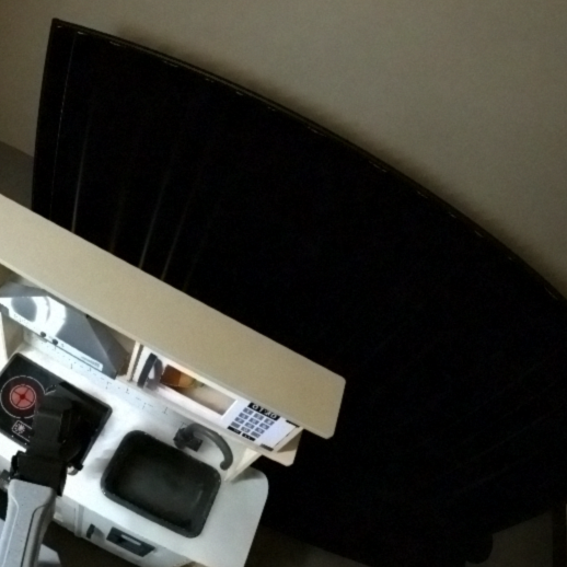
How do the surface at column 270, row 90 and the sink basin @ column 162, row 483 compare, which is closer to the camera?
A. the sink basin @ column 162, row 483 B. the surface at column 270, row 90

A

Tell me the distance from the viewpoint to the surface at column 307, row 193.
A. 139 cm B. 252 cm C. 459 cm

A

What's the z-distance of the surface at column 420, row 251 from the camera?
A. 136 cm B. 15 cm C. 31 cm D. 65 cm

A

